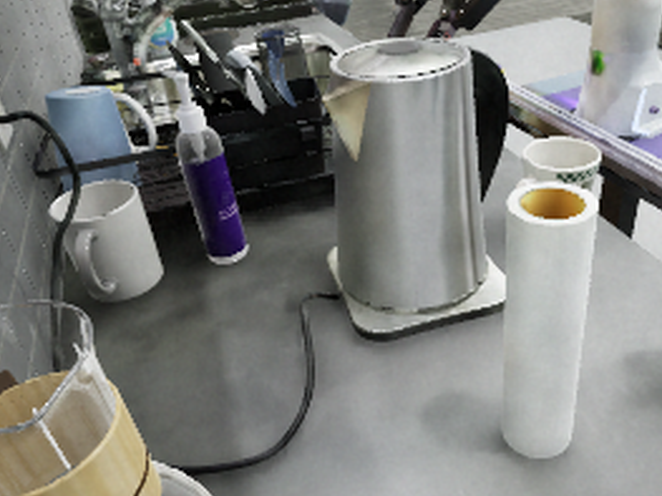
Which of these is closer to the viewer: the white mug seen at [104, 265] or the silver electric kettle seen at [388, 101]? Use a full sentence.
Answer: Checking the white mug seen at [104, 265] against the silver electric kettle seen at [388, 101], the one with less depth is the silver electric kettle.
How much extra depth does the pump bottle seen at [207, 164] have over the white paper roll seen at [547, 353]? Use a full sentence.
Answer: Depth-wise, the pump bottle seen at [207, 164] exceeds the white paper roll seen at [547, 353] by 27.0 centimeters.
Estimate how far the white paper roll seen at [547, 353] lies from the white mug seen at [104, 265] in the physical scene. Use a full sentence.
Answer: The estimated distance from the white paper roll seen at [547, 353] to the white mug seen at [104, 265] is 46.4 centimeters.
